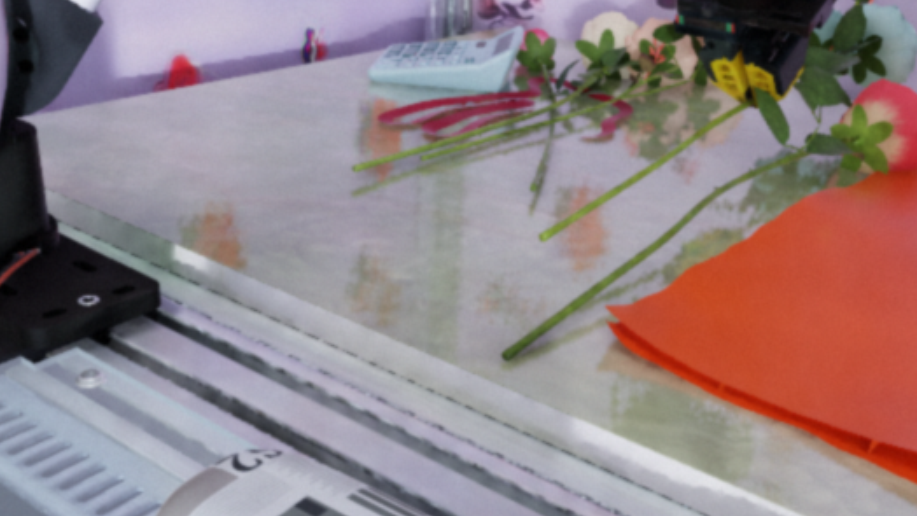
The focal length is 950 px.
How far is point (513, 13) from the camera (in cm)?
117.8
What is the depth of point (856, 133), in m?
0.74
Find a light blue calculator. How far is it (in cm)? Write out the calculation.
Position in the image: (482, 67)
Endpoints: (371, 78), (515, 58)
Size in the image = √((515 - 371)² + (78 - 58)²) = 145 px
Real size ≈ 13.7 cm
Distance from the camera = focal length · real size / size in the image = 950 · 13.7 / 145 = 89.8 cm
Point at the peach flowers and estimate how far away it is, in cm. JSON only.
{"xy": [657, 42], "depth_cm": 93.7}
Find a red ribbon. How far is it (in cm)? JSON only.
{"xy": [538, 81], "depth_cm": 94.0}
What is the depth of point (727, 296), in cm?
51.4
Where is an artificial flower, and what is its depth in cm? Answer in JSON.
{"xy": [886, 107], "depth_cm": 72.7}
